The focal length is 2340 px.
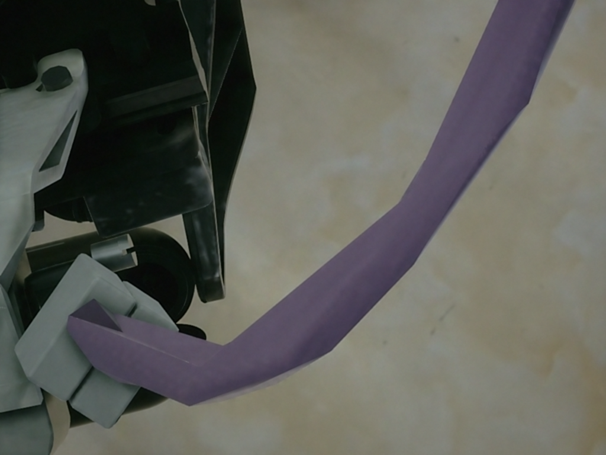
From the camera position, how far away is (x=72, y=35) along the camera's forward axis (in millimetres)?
406

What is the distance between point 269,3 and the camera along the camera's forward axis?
764mm

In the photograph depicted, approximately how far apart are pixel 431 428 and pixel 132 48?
13.78 inches

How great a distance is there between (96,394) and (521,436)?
15.99 inches

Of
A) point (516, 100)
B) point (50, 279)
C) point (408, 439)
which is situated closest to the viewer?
point (516, 100)

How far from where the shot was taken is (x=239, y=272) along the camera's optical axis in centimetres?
73.9

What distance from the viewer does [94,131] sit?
1.342 feet

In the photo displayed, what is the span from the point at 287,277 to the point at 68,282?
39.2 centimetres

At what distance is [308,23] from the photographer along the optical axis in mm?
764

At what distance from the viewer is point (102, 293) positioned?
338 mm

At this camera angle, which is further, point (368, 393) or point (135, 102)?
point (368, 393)

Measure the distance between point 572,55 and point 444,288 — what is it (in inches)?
3.57

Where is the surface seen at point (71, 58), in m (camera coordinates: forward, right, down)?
(0.406, -0.040, -0.029)

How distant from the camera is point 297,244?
0.743 meters

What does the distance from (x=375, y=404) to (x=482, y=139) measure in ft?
1.548

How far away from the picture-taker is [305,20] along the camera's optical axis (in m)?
0.764

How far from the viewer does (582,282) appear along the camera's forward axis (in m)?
0.749

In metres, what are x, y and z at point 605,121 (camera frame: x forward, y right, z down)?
(0.764, 0.098, -0.034)

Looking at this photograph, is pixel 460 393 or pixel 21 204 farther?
pixel 460 393

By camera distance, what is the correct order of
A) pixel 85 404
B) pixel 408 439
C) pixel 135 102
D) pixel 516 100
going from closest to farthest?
pixel 516 100 < pixel 85 404 < pixel 135 102 < pixel 408 439

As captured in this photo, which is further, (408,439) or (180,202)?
(408,439)

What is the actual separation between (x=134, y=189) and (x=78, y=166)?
11 mm

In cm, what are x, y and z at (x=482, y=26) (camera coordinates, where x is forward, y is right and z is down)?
(76.9, 5.9, -6.6)
